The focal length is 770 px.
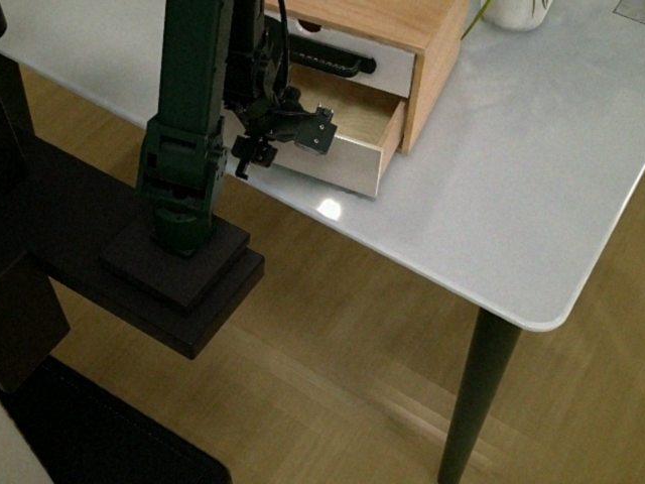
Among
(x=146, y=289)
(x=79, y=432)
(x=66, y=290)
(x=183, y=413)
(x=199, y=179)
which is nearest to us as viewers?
(x=199, y=179)

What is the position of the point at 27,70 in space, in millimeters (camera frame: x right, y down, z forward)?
(-929, -542, 2415)

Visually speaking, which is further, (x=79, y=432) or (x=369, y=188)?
(x=79, y=432)

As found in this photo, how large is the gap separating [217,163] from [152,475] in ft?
2.704

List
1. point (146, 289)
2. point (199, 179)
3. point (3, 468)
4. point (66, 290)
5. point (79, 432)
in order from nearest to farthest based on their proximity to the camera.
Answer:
point (199, 179)
point (146, 289)
point (3, 468)
point (79, 432)
point (66, 290)

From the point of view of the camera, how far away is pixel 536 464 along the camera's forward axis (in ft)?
5.570

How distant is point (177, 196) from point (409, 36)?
0.436 metres

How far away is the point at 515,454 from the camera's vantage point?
171.0cm

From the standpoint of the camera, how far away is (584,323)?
1.922 meters

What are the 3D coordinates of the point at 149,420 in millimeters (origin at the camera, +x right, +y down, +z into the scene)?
(-331, 343, 1472)

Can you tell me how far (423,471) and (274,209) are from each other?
31.81 inches

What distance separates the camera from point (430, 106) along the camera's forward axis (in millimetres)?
1259

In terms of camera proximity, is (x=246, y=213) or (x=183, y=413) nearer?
(x=183, y=413)

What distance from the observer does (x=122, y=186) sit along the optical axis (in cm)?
92.2

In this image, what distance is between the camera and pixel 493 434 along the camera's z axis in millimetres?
1736

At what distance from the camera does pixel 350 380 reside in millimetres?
1803

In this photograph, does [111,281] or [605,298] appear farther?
[605,298]

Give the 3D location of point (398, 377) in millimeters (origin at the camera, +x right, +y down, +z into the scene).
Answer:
(178, 318, 1813)

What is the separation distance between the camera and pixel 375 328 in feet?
6.206

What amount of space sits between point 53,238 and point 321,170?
1.380 ft

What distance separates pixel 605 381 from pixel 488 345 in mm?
752

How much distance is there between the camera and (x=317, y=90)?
1.246 meters

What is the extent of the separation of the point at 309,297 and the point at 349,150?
2.948ft
